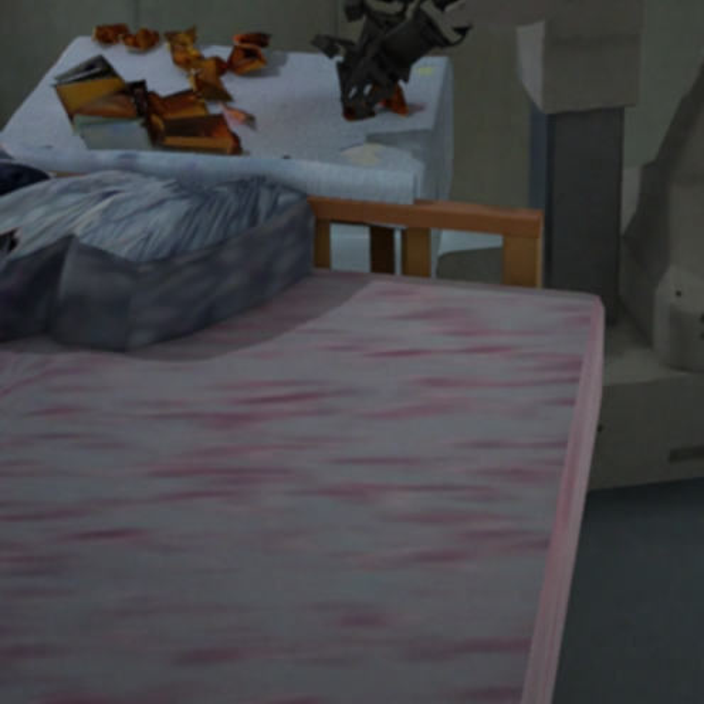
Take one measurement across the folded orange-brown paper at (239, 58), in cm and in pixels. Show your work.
True size ≈ 6.1 cm
Opposite edges: (227, 64), (260, 51)
Apparent size = √((260 - 227)² + (64 - 51)²) = 35 px
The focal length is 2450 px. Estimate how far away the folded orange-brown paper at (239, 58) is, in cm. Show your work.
Distance from the camera = focal length × true size / apparent size = 2450 × 6.1 / 35 = 427.0 cm
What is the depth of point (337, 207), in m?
3.479
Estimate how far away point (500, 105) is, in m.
4.686
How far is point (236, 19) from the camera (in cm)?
466.9
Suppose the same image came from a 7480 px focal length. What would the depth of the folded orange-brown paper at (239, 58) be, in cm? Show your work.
Distance from the camera = focal length × true size / apparent size = 7480 × 6.1 / 35 = 1303.7 cm
